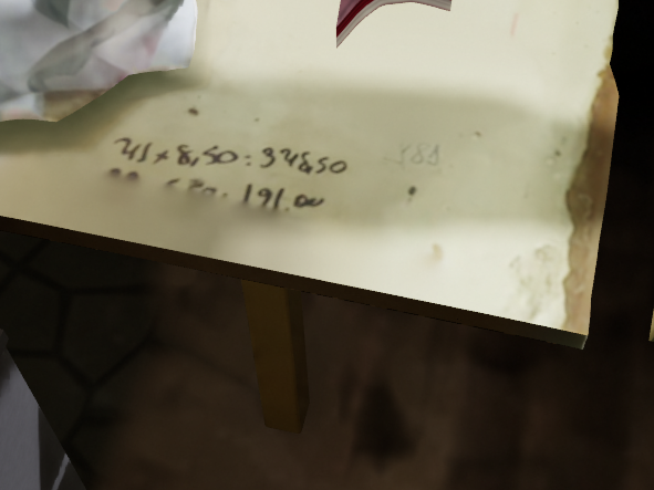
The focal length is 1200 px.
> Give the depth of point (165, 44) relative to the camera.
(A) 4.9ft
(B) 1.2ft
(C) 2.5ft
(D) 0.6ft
(C)
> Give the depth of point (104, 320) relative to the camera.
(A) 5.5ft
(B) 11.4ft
(A)
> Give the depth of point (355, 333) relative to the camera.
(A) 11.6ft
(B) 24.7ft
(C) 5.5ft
(C)
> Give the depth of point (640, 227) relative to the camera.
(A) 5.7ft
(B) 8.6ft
(A)
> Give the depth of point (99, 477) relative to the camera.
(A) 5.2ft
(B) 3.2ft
(A)
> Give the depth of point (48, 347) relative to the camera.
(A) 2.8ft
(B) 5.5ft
(B)
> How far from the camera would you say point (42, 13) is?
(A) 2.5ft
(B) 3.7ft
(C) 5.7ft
(A)
